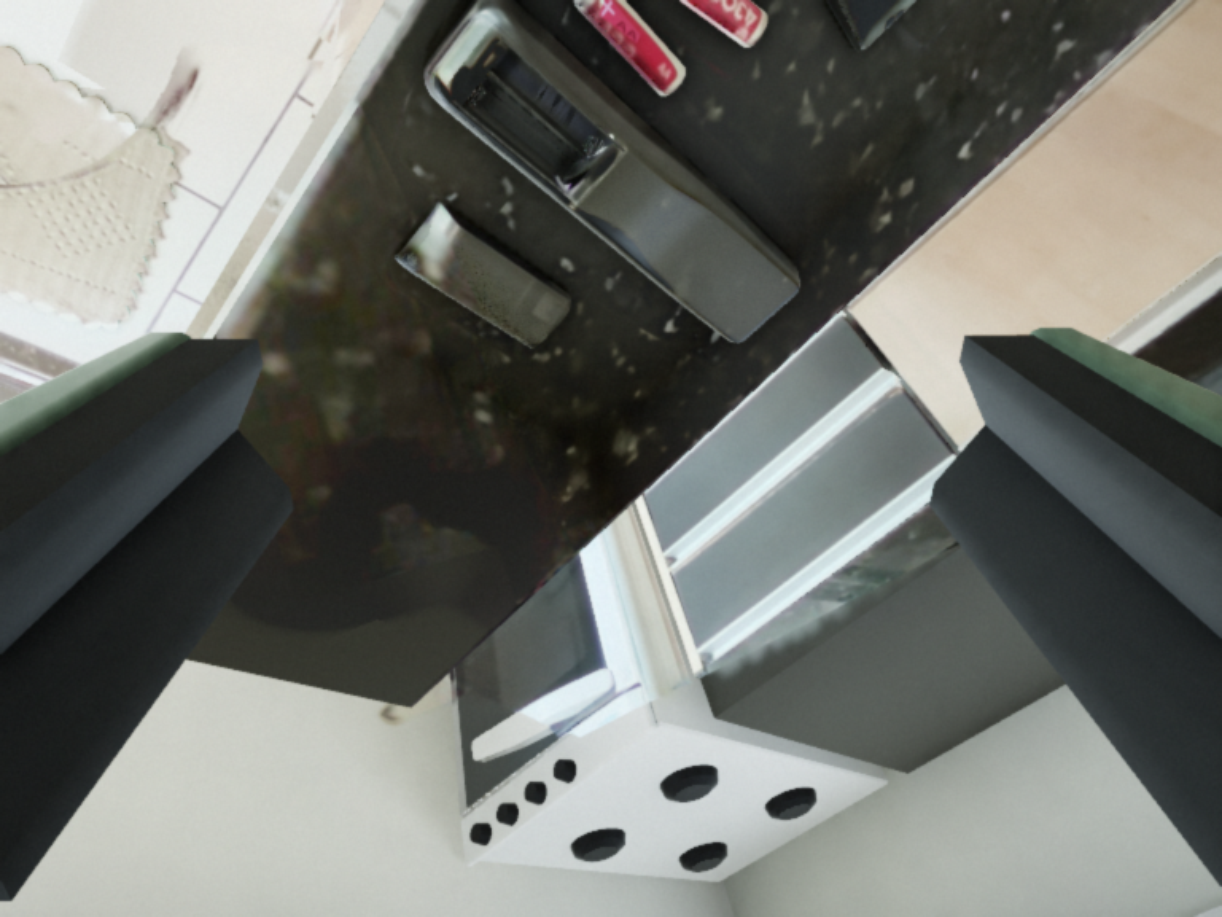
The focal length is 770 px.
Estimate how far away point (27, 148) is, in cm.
126.3
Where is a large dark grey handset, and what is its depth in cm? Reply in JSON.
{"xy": [673, 217], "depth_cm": 33.7}
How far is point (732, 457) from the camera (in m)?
1.266
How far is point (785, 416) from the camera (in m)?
1.216
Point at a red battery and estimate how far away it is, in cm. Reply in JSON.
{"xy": [632, 27], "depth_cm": 29.2}
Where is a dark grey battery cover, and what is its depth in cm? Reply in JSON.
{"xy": [452, 268], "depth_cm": 34.4}
